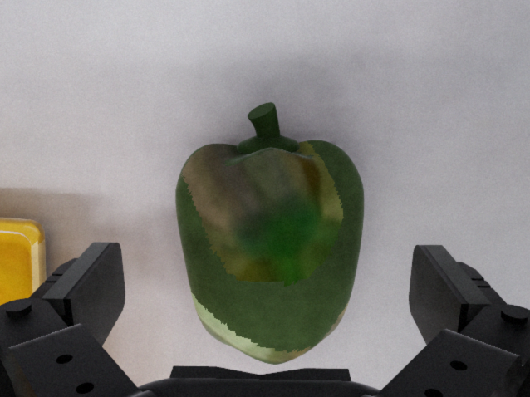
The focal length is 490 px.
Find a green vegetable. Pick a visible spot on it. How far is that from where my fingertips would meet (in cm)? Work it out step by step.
Where the fingertips would meet: at (265, 264), depth ≈ 15.2 cm
Green vegetable: at (304, 203), depth ≈ 14.5 cm
Forward = object depth − fingertip depth = 14.5 − 15.2 = -0.7 cm
Right of the fingertips ≈ 1.1 cm
Down from the fingertips ≈ -1.9 cm
Total distance = √(forward² + right² + down²) = √((-0.7)² + 1.1² + (-1.9)²) = 2.3 cm
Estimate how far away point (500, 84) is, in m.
0.18
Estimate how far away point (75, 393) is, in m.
0.07
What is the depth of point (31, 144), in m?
0.20
